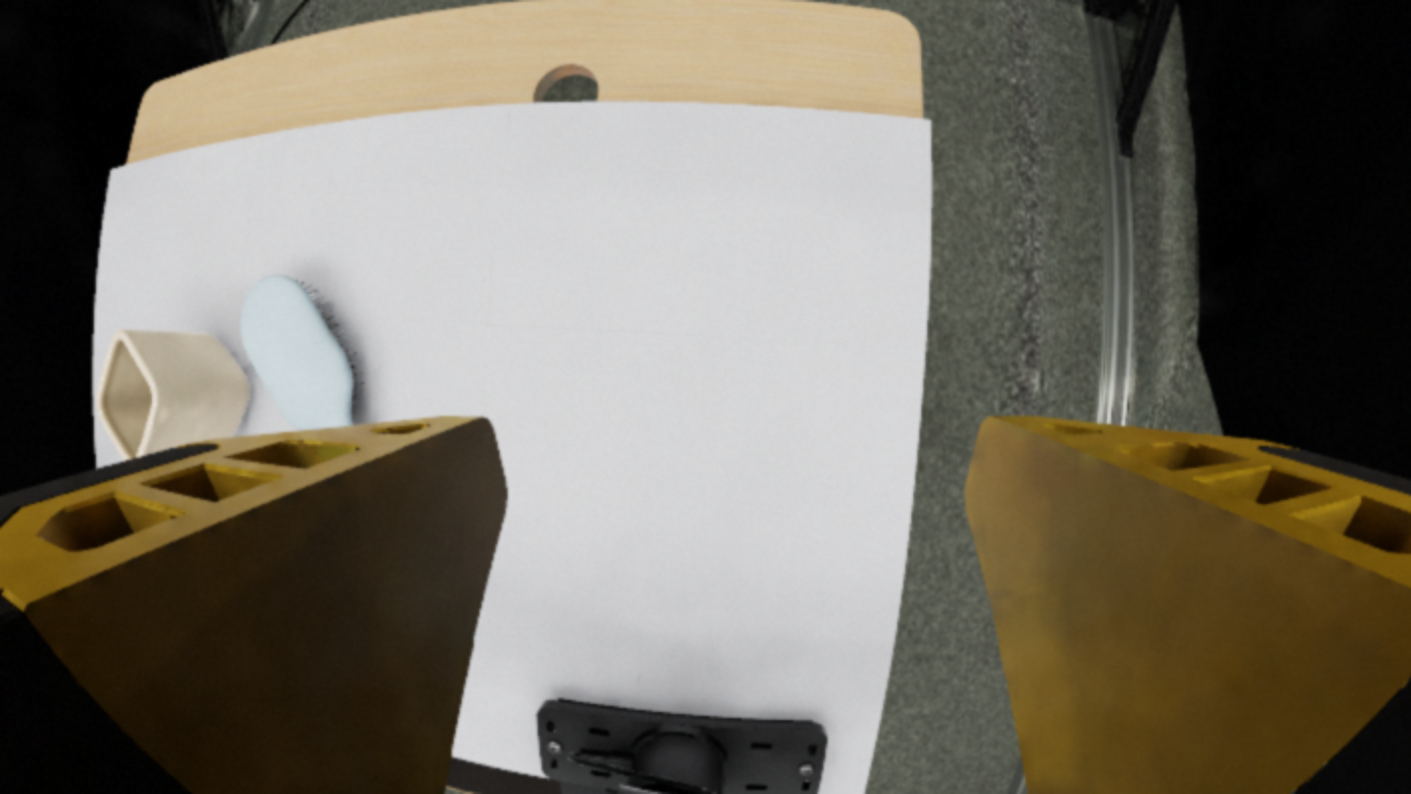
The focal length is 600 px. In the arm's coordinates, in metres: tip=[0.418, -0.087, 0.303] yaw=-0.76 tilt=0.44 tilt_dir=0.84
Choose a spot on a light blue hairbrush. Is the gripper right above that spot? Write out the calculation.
Light blue hairbrush: pixel (308, 371)
Spot straight below the gripper: (737, 372)
Error right in the picture ≈ -0.279 m
Error up in the picture ≈ -0.001 m
Picture right, in the arm's axes = (cos(yaw), sin(yaw)) = (cos(-0.76), sin(-0.76)) = (0.725, -0.689)
Picture up, in the arm's axes = (-sin(yaw), cos(yaw)) = (0.689, 0.725)
Move = error right × picture right + error up × picture up = -0.279 × (0.725, -0.689) + (-0.001) × (0.689, 0.725) = (-0.203, 0.192) m
Target = tip + move = (0.418, -0.087) + (-0.203, 0.192) = (0.215, 0.105) m
Distance to move = √((-0.203)² + 0.192²) = 0.279 m
Lined up (within 0.02 m)? 0.279 ≥ 0.02, so no
